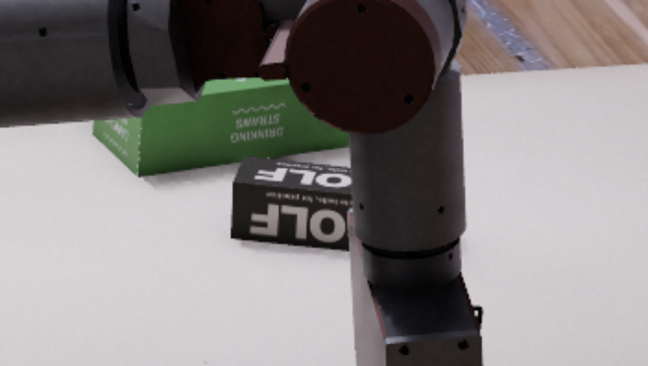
Input: What's the z-distance of point x=639, y=305 from the camera?
Output: approx. 228 centimeters
Input: I want to know how far the black packet @ x=257, y=206 is from the camera.
Output: approx. 233 centimeters
Input: Estimate the real-world distance between point x=636, y=246 and the black packet @ x=257, y=206.
Output: approx. 23 centimeters
Input: Estimate the true distance between point x=338, y=281 and point x=4, y=145.
Output: approx. 28 centimeters
Input: Give me the depth of point x=36, y=182.
Output: approx. 241 centimeters
Input: Tell me how far into the scene point x=98, y=281 sits, measured from the camera.
Output: approx. 228 centimeters
